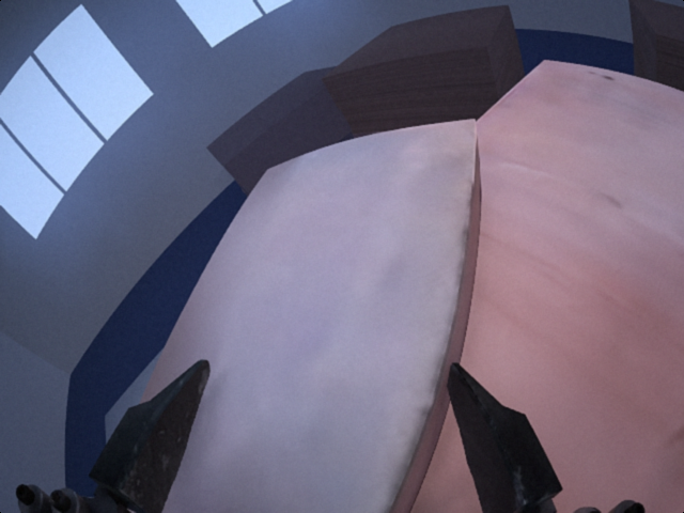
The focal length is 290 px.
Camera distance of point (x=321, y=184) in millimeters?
170 millimetres.

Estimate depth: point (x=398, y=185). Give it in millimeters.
135 millimetres.

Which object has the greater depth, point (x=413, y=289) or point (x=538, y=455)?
Point (x=413, y=289).

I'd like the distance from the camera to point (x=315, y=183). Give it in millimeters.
175 millimetres.

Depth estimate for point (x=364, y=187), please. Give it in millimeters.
146 millimetres.

